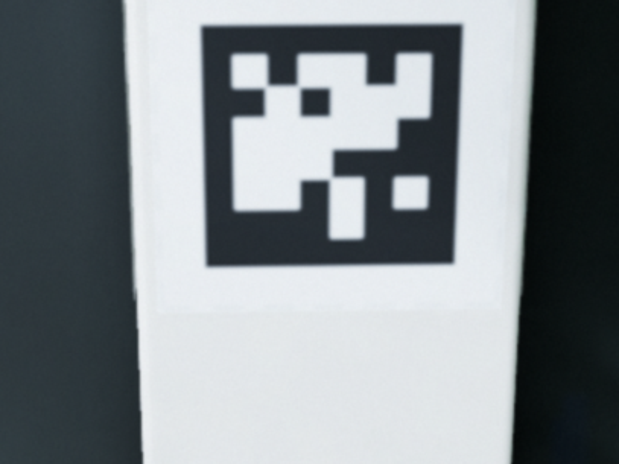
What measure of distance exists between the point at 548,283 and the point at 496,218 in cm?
3.7

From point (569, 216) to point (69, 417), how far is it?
0.053 metres

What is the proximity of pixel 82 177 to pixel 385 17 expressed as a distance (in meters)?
0.046

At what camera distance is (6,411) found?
170 mm

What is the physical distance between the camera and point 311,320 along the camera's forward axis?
13.4 centimetres

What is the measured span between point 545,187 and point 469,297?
0.032 meters

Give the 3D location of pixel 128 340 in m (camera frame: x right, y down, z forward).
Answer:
(-0.018, 0.011, 0.168)

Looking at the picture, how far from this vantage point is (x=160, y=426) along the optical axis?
137 mm

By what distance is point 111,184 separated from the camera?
6.35 inches

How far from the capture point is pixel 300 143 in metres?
0.128

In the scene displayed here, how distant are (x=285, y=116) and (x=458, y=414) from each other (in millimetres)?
29

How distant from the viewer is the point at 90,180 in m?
0.161

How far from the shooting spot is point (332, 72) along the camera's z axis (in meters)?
0.126

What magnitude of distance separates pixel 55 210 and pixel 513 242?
0.163ft

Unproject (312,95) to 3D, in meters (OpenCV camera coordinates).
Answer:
(0.000, -0.010, 0.127)

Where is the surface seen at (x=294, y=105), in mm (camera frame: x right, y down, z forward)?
(-1, -9, 127)

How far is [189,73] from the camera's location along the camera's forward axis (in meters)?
0.126

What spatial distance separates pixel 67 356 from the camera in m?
0.168
